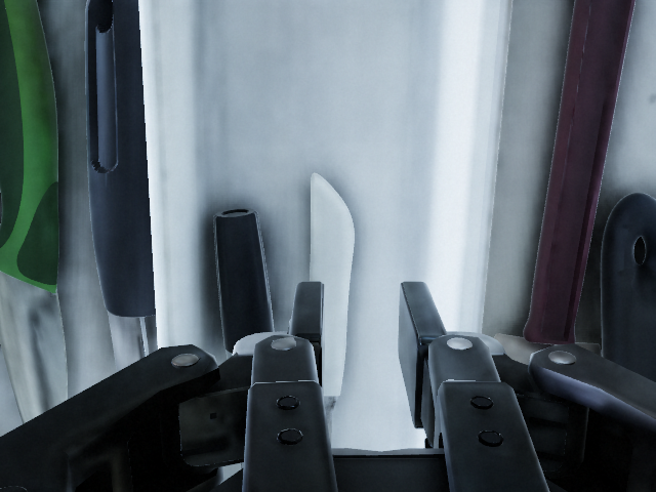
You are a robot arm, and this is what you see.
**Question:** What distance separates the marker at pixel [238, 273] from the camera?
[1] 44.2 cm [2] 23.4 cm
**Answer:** 2

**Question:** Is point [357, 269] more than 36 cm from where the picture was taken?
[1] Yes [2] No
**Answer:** 2

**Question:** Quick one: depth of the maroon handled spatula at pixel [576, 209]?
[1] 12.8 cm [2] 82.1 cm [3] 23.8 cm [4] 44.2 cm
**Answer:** 3

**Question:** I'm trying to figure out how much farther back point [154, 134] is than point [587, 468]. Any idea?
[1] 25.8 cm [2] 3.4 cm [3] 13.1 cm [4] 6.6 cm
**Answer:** 4

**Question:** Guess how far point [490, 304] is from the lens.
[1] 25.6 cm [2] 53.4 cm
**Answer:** 1

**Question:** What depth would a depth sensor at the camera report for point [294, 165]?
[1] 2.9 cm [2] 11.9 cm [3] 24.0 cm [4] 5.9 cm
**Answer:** 3

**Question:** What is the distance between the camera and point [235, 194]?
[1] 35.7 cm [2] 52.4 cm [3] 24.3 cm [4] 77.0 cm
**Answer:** 3

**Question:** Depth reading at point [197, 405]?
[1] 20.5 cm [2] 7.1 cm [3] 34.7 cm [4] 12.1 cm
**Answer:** 4

